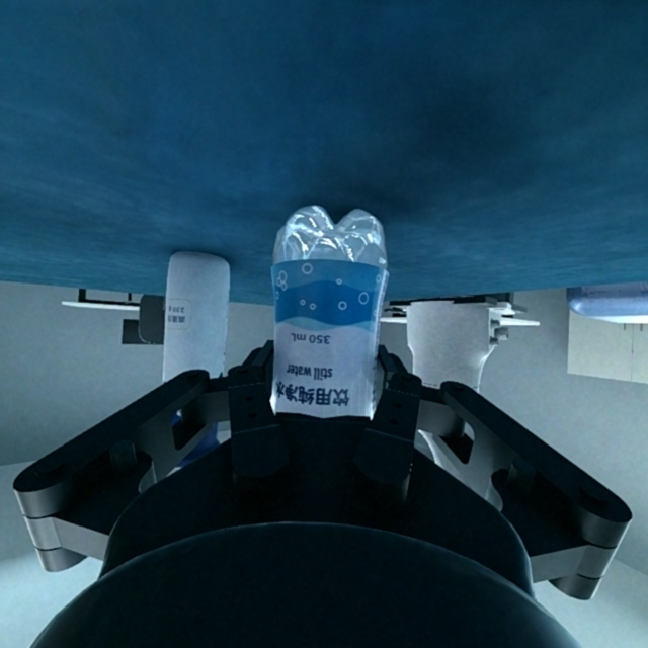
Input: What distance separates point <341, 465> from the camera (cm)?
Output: about 6.8cm
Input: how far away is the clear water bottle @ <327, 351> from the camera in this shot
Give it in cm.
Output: about 11.9cm
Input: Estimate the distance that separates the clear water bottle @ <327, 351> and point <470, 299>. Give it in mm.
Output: about 367mm
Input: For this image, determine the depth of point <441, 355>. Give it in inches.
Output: about 17.5in
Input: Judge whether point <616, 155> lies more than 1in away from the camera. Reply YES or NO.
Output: YES
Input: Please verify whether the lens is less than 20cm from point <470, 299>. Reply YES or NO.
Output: NO
